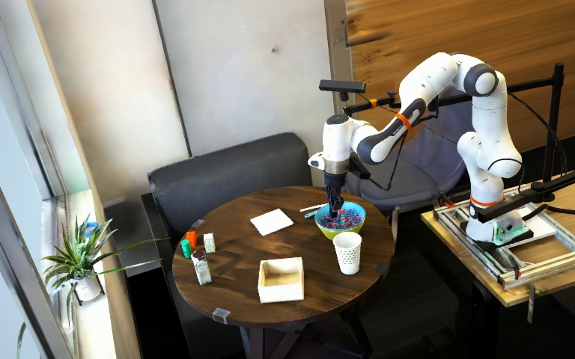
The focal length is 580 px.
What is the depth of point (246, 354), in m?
2.489
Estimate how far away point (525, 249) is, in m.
2.159
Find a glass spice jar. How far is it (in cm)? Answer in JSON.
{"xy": [203, 270], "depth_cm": 185.7}
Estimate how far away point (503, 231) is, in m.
2.114
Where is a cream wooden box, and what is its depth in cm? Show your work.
Pixel: (290, 271)
Edges: (258, 282), (303, 278)
Size in pixels = sqrt((303 - 258)**2 + (282 - 278)**2) = 45 px
Real size ~ 13.9 cm
Distance = focal length * real size / size in pixels = 580 * 13.9 / 45 = 179.2 cm
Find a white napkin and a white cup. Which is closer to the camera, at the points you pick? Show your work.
White napkin: pixel (280, 221), depth ~ 213.2 cm
White cup: pixel (349, 250), depth ~ 176.9 cm
Compare the depths: 176.9 < 213.2
Closer to the camera: white cup
